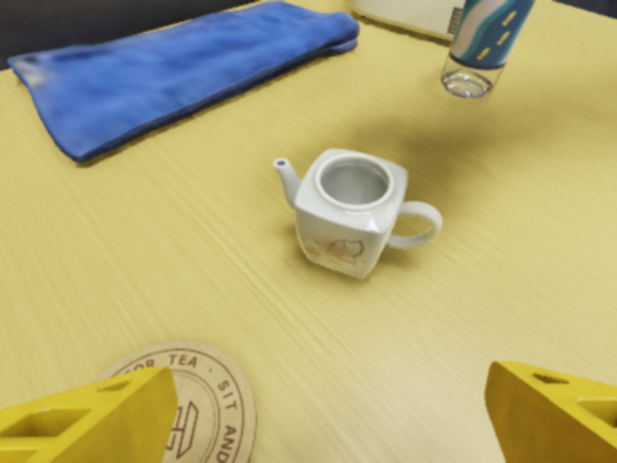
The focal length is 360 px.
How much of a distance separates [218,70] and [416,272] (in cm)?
29.3

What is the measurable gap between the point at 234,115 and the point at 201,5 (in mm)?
307

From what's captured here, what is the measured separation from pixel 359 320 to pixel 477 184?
0.173 m

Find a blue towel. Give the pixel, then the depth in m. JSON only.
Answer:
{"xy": [81, 99], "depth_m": 0.363}

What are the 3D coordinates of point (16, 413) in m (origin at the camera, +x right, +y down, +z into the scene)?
(-0.054, 0.033, 0.069)

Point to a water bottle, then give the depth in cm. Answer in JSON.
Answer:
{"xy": [481, 67], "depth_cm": 36.9}

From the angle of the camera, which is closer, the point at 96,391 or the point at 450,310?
the point at 96,391

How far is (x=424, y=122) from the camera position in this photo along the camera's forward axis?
37.5 cm

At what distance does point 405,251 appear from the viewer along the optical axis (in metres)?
0.266

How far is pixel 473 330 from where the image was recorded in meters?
0.225

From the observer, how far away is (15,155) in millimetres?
337

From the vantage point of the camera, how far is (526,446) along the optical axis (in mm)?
75

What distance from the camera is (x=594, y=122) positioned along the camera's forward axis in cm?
37.7

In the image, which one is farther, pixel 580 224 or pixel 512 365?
pixel 580 224

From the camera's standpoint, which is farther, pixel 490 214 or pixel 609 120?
pixel 609 120

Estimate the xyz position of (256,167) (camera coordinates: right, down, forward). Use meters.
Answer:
(-0.046, -0.058, 0.327)

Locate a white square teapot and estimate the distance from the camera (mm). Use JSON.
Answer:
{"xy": [331, 200], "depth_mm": 201}

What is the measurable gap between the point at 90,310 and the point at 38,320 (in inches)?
1.17

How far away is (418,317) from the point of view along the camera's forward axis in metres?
0.231

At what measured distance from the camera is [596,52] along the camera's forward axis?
0.488 m
